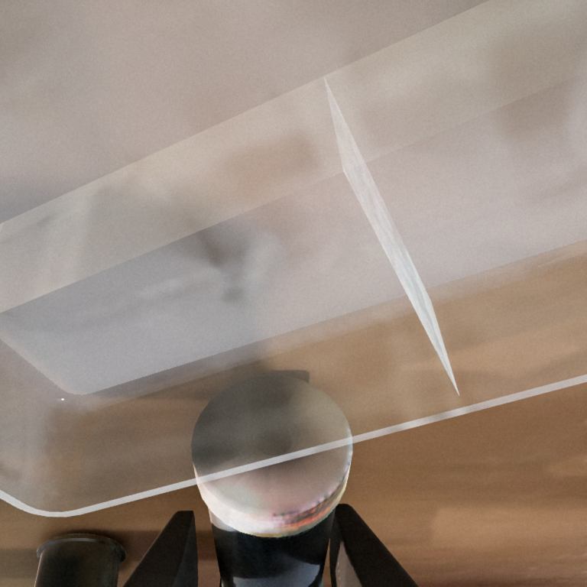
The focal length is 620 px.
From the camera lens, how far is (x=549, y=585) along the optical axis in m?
0.16

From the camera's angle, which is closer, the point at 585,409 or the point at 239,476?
the point at 239,476

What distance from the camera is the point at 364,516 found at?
0.12m

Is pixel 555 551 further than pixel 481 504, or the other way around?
pixel 555 551

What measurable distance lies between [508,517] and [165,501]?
2.79 inches

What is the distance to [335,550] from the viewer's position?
0.326 ft

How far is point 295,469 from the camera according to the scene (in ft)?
0.25

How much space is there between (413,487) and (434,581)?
5.5 centimetres

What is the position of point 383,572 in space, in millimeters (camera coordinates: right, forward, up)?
(12, 80, -36)

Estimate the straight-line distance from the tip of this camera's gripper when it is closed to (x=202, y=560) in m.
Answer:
0.04

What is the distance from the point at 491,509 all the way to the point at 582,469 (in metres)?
0.02

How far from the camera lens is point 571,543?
0.14m

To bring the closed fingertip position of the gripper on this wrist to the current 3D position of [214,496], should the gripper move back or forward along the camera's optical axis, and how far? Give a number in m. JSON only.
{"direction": "back", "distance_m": 0.032}

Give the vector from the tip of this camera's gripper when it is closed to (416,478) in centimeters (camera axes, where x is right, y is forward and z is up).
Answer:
(2.8, 0.7, 0.8)

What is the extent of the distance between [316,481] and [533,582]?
0.385ft

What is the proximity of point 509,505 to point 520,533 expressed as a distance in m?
0.02

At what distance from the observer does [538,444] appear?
0.11m

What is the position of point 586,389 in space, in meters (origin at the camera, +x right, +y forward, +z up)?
(0.045, 0.095, -0.015)

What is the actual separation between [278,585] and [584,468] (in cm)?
6.2

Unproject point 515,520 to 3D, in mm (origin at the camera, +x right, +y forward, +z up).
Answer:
(47, 130, -48)

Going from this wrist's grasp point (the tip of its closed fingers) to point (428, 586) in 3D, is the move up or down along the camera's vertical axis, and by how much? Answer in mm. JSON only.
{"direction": "down", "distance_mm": 33}

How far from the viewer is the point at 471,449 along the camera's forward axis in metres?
0.11

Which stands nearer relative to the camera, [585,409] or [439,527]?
[585,409]

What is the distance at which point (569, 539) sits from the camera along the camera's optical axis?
14.1cm

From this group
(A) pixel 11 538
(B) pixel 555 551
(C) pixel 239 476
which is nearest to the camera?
(C) pixel 239 476

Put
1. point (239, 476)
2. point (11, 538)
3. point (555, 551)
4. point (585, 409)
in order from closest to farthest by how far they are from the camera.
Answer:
point (239, 476) → point (585, 409) → point (11, 538) → point (555, 551)

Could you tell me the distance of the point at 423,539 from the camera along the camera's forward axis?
135 millimetres
